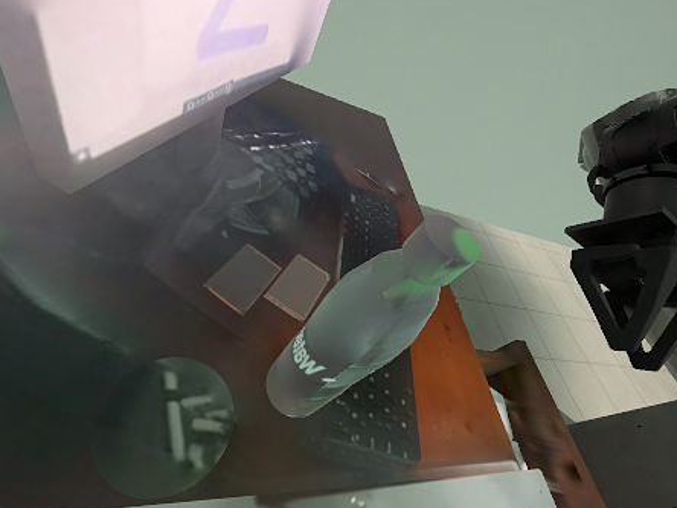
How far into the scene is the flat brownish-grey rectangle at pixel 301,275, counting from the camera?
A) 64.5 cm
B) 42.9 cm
B) 42.9 cm
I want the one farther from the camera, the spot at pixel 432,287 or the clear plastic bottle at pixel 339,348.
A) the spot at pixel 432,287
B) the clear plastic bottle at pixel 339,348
B) the clear plastic bottle at pixel 339,348
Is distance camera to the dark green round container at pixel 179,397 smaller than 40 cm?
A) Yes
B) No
A) Yes
